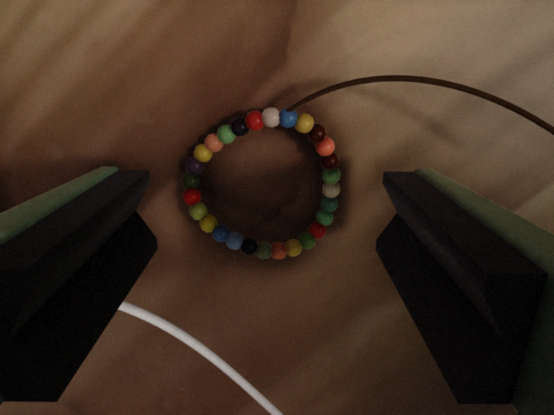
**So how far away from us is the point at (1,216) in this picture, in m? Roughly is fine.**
~0.06m

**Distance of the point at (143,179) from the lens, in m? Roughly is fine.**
~0.09m

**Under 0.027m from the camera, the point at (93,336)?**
no

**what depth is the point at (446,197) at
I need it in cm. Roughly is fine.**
~8cm

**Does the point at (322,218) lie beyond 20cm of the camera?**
no

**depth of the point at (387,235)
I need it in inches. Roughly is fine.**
~4in

